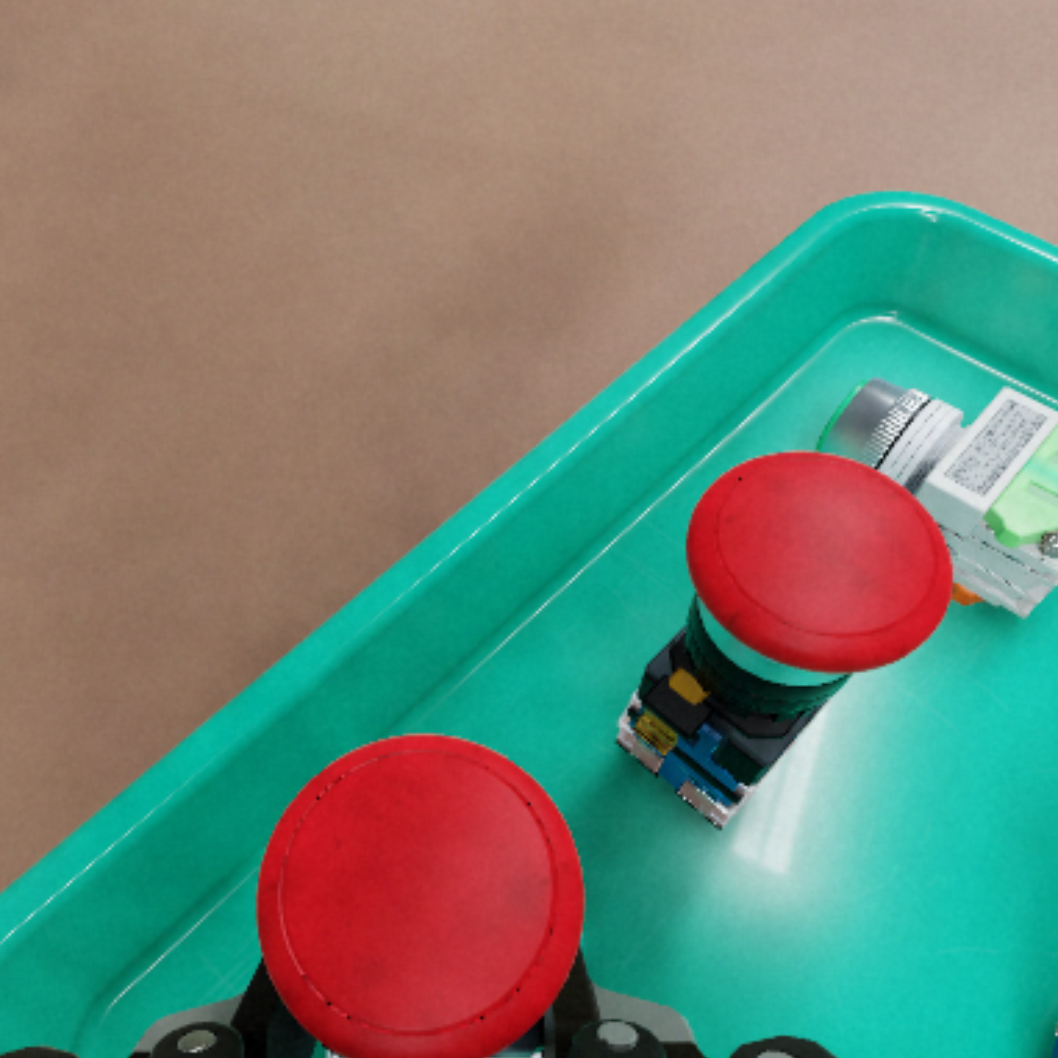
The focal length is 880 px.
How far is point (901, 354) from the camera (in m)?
0.258
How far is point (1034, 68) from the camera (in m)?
0.384
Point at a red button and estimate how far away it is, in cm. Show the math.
Location: (401, 853)
Opposite edges: (256, 903), (583, 903)
Span in pixels = 583 - 256 = 327 px
Actual span ≈ 3.8 cm
Distance from the camera = focal length · actual span / span in pixels = 880 · 3.8 / 327 = 10.2 cm
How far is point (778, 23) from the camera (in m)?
0.412
